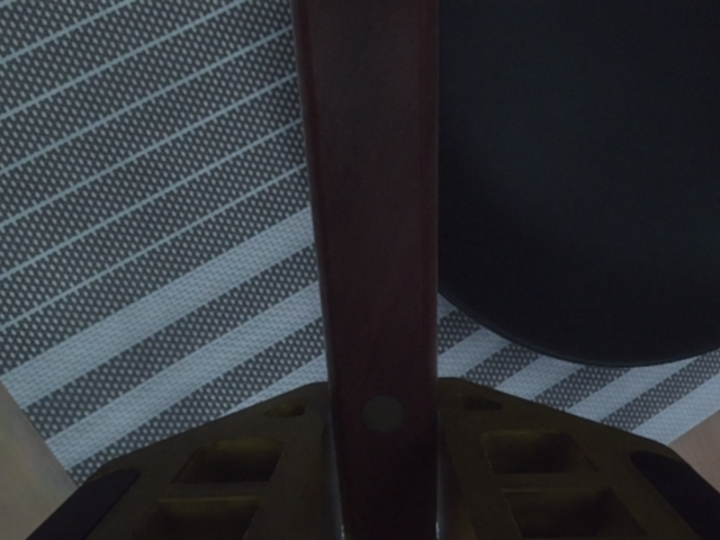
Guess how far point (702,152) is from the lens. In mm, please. roughly 198 millimetres
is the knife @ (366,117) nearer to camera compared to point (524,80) yes
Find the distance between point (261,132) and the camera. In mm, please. roughly 177 millimetres
